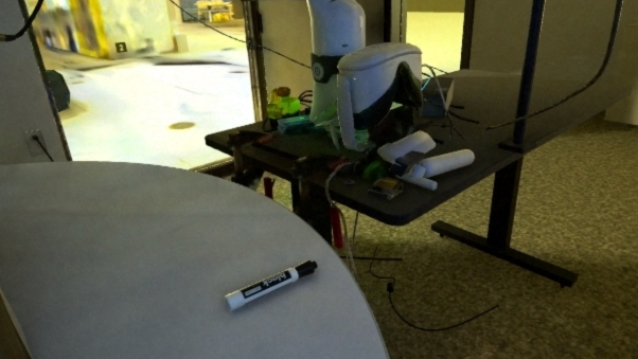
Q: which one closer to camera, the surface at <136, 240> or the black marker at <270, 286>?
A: the black marker at <270, 286>
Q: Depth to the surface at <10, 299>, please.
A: 21.6 inches
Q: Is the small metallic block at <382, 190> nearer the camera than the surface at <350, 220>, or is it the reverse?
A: the small metallic block at <382, 190>
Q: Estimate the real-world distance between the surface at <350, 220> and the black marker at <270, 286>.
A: 65.4 inches
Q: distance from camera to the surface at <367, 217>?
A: 86.1 inches
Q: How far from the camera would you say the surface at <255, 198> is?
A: 30.6 inches
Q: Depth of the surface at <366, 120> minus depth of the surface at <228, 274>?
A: 6.0 inches
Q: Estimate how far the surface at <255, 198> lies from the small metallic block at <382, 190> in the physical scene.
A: 8.8 inches
